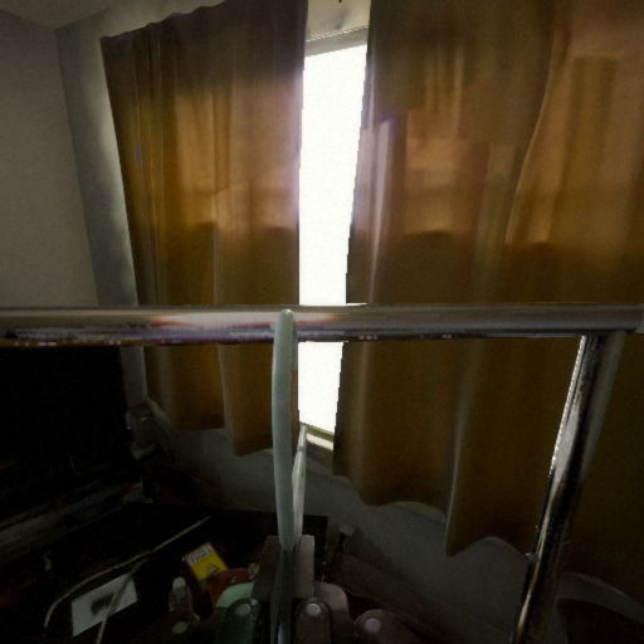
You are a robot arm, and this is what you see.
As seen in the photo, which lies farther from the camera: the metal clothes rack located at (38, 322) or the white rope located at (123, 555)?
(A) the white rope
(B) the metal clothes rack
(A)
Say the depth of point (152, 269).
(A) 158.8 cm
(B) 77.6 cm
(A)
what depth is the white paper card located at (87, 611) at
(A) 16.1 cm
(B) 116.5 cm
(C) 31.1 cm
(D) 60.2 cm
(B)
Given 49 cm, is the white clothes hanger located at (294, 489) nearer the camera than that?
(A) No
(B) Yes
(B)
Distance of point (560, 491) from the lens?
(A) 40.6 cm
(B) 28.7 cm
(B)
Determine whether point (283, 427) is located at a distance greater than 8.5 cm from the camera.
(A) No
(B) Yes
(B)
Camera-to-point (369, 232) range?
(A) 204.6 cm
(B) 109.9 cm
(B)
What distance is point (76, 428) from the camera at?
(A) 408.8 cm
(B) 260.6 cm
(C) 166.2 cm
(C)
